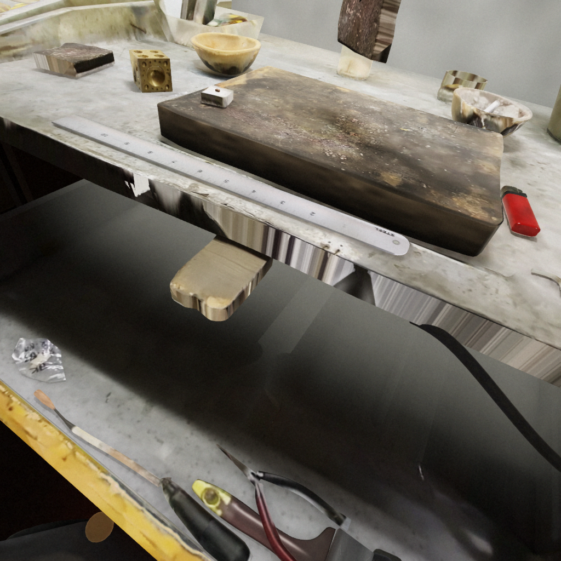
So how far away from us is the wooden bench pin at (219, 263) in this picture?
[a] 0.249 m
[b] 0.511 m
a
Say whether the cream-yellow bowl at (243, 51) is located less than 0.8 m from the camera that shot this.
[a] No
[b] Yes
b
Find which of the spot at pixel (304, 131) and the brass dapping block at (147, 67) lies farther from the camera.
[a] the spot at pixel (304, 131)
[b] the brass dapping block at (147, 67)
b
